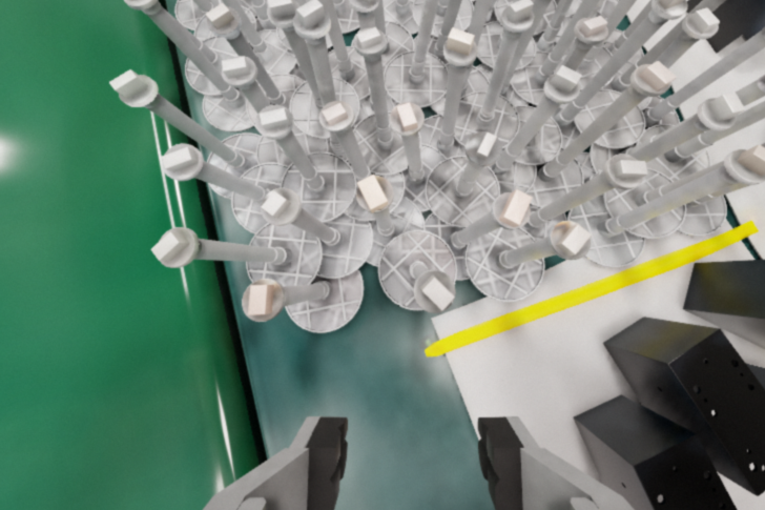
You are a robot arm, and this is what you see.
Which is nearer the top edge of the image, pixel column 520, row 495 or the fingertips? The fingertips are closer to the top edge than pixel column 520, row 495.
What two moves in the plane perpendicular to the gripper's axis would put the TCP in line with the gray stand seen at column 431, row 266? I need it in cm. It's 3.1cm to the right and 4.6cm up.
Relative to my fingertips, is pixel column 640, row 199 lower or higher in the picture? Pixel column 640, row 199 is higher in the picture.
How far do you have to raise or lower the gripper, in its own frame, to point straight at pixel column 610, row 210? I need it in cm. Move 11.7cm up.
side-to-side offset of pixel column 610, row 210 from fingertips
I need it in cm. That's 26.2cm to the right.
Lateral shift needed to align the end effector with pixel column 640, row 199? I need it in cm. Looks like 29.4cm to the right.
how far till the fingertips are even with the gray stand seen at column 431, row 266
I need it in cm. 21.1cm forward.
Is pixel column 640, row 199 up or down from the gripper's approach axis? Move up.
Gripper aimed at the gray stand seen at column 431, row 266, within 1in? No
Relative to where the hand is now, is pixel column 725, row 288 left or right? Confirmed: right.
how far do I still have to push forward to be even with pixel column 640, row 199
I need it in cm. 21.0cm forward.
